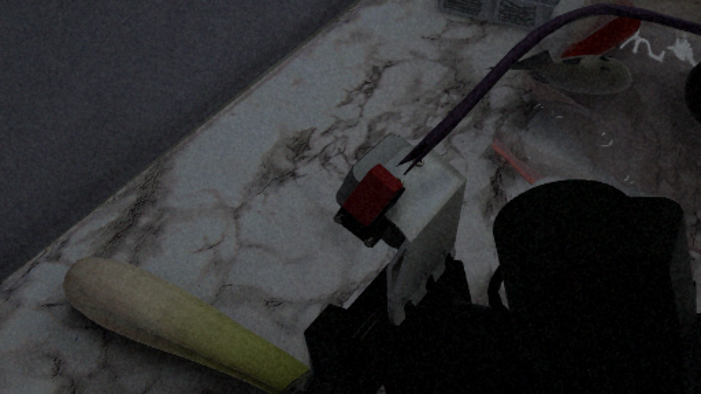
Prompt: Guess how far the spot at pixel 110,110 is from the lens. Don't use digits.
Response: Six hundred twelve millimetres

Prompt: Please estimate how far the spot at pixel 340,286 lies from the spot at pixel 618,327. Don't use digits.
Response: Three hundred twenty-four millimetres

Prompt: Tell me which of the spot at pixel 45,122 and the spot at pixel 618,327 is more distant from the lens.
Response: The spot at pixel 45,122

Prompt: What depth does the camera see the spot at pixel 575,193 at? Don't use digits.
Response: Three hundred thirty-nine millimetres

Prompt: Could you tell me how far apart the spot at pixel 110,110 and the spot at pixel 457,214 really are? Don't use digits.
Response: Three hundred fifteen millimetres

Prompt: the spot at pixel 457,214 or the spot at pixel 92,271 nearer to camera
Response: The spot at pixel 457,214

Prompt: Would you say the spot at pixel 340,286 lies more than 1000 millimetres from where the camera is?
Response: No

